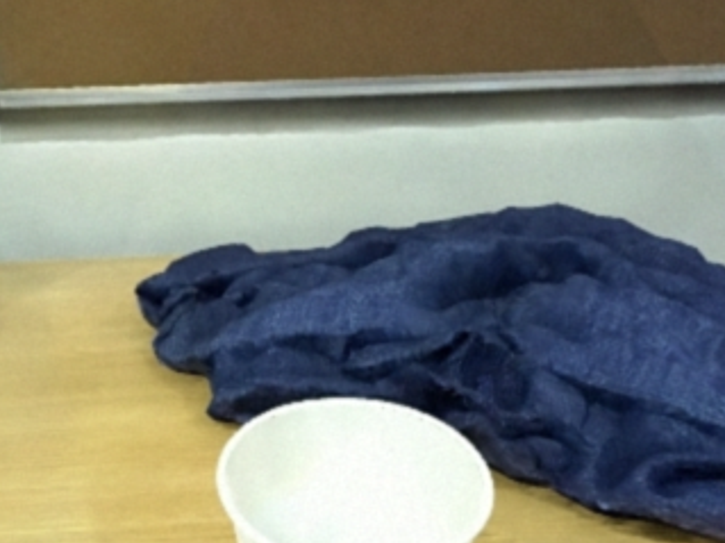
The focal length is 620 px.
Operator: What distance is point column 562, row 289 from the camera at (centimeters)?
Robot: 43.0 centimeters
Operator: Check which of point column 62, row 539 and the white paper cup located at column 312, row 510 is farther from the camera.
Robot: point column 62, row 539
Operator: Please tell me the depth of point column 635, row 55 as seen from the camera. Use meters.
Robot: 0.799 meters
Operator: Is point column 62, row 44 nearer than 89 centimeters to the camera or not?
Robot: yep
